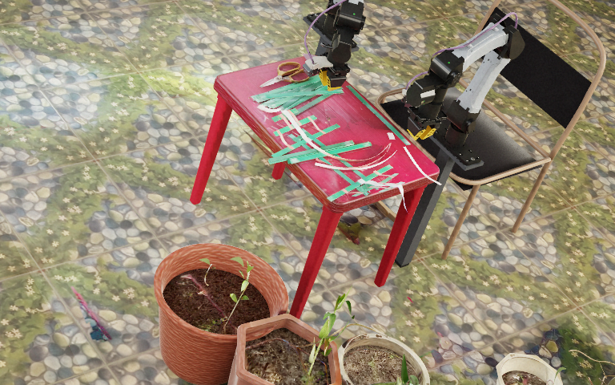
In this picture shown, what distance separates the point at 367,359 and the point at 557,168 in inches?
63.78

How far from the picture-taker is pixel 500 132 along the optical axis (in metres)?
4.148

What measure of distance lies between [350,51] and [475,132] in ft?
2.600

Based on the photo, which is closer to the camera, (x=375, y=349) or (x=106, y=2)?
(x=375, y=349)

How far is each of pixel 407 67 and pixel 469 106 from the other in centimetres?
144.3

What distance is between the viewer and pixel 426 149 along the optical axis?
394.8 centimetres

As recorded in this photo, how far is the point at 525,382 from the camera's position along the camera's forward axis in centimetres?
351.8

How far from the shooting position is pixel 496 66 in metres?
3.453

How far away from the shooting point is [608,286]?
416.2 cm

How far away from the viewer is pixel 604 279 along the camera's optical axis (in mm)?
4186

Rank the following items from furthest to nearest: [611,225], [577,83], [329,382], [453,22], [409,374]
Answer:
[453,22]
[611,225]
[577,83]
[409,374]
[329,382]

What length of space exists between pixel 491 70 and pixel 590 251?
1115 millimetres

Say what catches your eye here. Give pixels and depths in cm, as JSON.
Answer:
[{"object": "chair", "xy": [556, 76], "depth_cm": 399.9}, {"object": "green strip", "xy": [322, 93], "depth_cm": 368.4}, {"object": "scissors", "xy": [273, 80], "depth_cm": 365.8}, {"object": "brown pot", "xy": [318, 365], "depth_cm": 314.6}]

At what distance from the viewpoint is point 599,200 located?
4560mm

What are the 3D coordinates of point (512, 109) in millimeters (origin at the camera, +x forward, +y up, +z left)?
(4900, 342, -847)

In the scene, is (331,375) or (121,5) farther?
(121,5)

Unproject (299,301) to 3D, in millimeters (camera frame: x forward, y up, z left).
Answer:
(3561, -325, 23)

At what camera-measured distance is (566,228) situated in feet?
14.311
